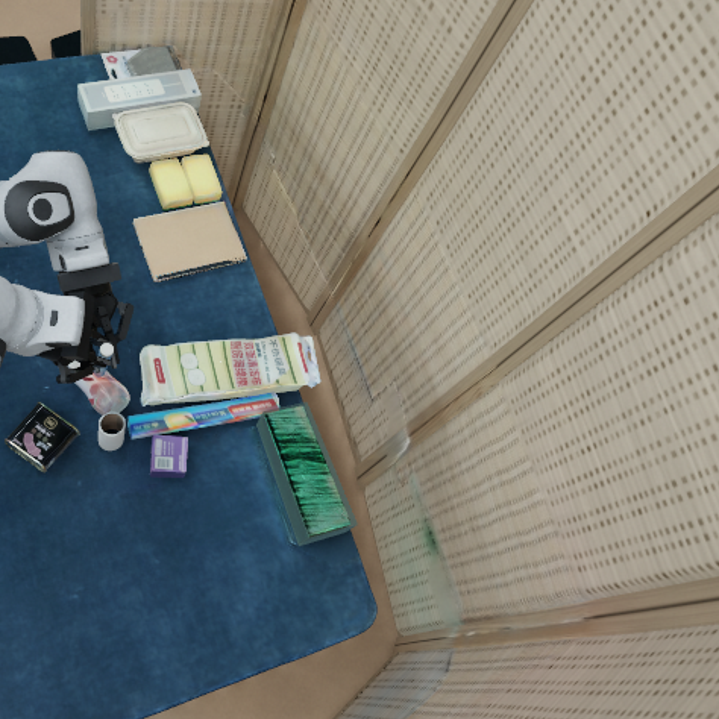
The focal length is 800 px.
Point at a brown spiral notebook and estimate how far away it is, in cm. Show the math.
Location: (191, 251)
Opposite edges: (142, 251), (235, 230)
Size in the image = sqrt((235 - 142)**2 + (251 - 230)**2) = 95 px
Real size ~ 20.9 cm
Depth = focal length * real size / size in the image = 800 * 20.9 / 95 = 176.0 cm
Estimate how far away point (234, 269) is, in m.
1.738
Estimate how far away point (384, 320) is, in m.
2.071
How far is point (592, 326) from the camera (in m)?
1.321
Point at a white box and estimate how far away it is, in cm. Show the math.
Location: (185, 85)
Opposite edges: (80, 107), (200, 90)
Size in the image = sqrt((200 - 80)**2 + (107 - 90)**2) = 121 px
Real size ~ 26.7 cm
Depth = focal length * real size / size in the image = 800 * 26.7 / 121 = 176.5 cm
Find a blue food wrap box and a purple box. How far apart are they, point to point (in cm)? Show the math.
Blue food wrap box: pixel (155, 427), depth ~ 152.3 cm
Purple box: pixel (175, 463), depth ~ 150.1 cm
Difference in the image plane ~ 7.8 cm
Depth difference = 152.3 - 150.1 = 2.2 cm
Total distance = sqrt(difference in the image plane**2 + depth difference**2) = sqrt(7.8**2 + 2.2**2) = 8.1 cm
